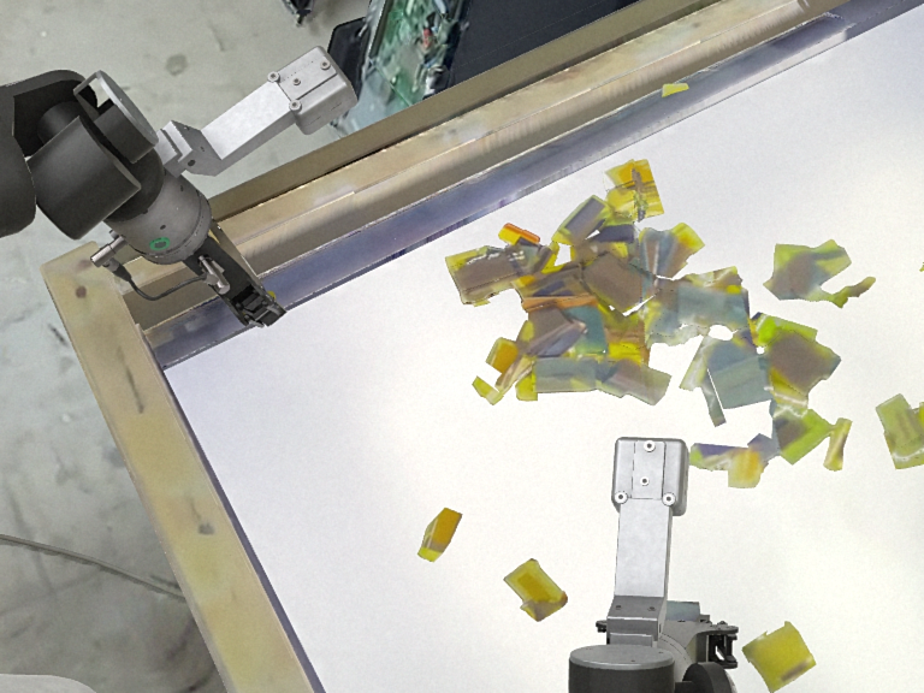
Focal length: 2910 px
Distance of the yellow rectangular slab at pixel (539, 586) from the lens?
Approx. 1.92 m.
